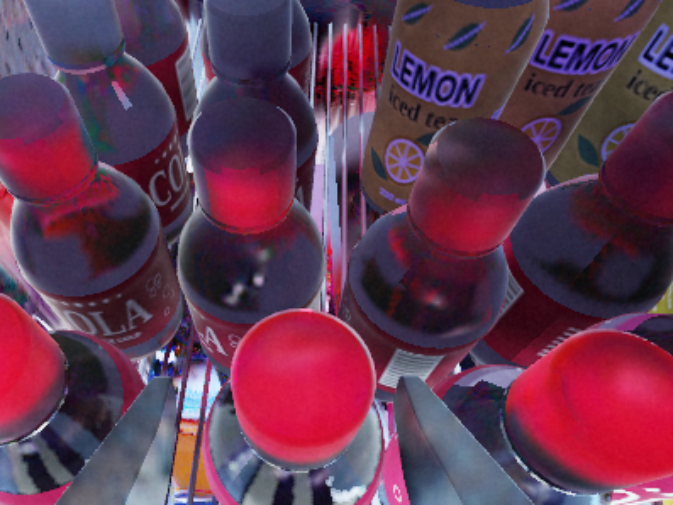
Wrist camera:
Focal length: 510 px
**Give me the range from the camera to the red capped cola bottle at (311, 478).**
About 11.5 centimetres.

**Relative to point (421, 412), how far back does point (209, 419) sit?**
About 3.3 centimetres.

**Tell me how far into the scene point (285, 0) sits, measured from the camera.**
About 15.4 centimetres.

**What is the depth value of point (22, 199)?**
About 13.4 centimetres.

